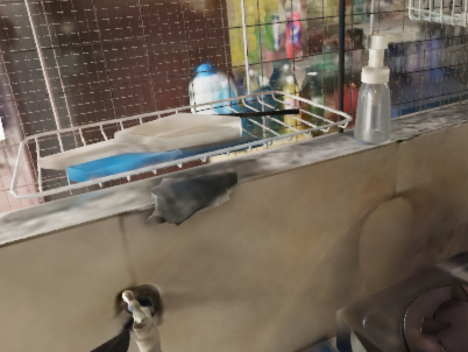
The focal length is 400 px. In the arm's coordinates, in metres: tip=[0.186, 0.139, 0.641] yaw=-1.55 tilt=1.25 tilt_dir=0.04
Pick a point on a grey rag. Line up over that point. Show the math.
Grey rag: at (185, 192)
Going straight down, the gripper lands: below the picture
Offset right in the picture ≈ -0.089 m
Offset up in the picture ≈ 0.304 m
Picture right, in the arm's axes = (cos(yaw), sin(yaw)) = (cos(-1.55), sin(-1.55)) = (0.021, -1.000)
Picture up, in the arm's axes = (-sin(yaw), cos(yaw)) = (1.000, 0.021)
Move = offset right · picture right + offset up · picture up = -0.089 · (0.021, -1.000) + 0.304 · (1.000, 0.021) = (0.302, 0.095) m
New position = tip + move = (0.186, 0.139) + (0.302, 0.095) = (0.488, 0.234) m
Length of the move = √(0.302² + 0.095²) = 0.317 m
Lined up already (within 0.02 m)? 0.317 ≥ 0.02, so no
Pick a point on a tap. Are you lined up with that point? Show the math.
Tap: at (144, 297)
Going straight down, the gripper lands: below the picture
Offset right in the picture ≈ -0.153 m
Offset up in the picture ≈ 0.277 m
Picture right, in the arm's axes = (cos(yaw), sin(yaw)) = (cos(-1.55), sin(-1.55)) = (0.021, -1.000)
Picture up, in the arm's axes = (-sin(yaw), cos(yaw)) = (1.000, 0.021)
Move = offset right · picture right + offset up · picture up = -0.153 · (0.021, -1.000) + 0.277 · (1.000, 0.021) = (0.274, 0.159) m
New position = tip + move = (0.186, 0.139) + (0.274, 0.159) = (0.460, 0.298) m
Length of the move = √(0.274² + 0.159²) = 0.317 m
Lined up (within 0.02 m)? 0.317 ≥ 0.02, so no
